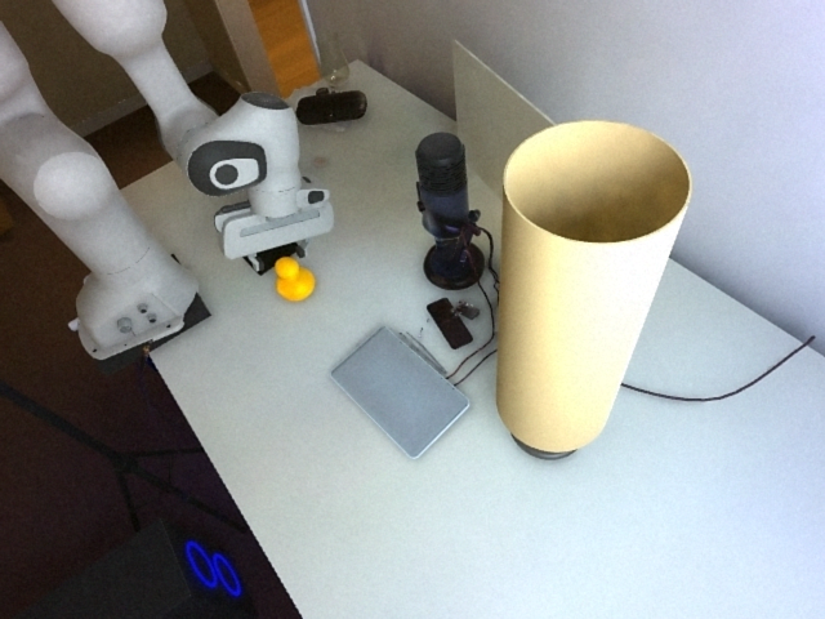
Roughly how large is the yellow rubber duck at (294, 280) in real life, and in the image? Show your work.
True size ≈ 7.3 cm
Endpoints: (294, 260), (294, 300)
Size in pixels = 300 - 260 = 40 px
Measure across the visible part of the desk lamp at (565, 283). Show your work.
True size ≈ 13.7 cm
Endpoints: (500, 259), (646, 314)
Size in pixels = √((646 - 500)² + (314 - 259)²) = 156 px
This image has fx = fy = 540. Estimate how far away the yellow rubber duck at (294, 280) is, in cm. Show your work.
Distance from the camera = focal length × true size / size in pixels = 540 × 7.3 / 40 = 98.5 cm
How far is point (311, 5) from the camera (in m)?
1.597
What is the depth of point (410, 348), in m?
0.896
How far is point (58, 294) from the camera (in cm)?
211.6
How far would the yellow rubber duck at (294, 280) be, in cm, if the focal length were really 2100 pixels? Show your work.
Distance from the camera = focal length × true size / size in pixels = 2100 × 7.3 / 40 = 383.2 cm
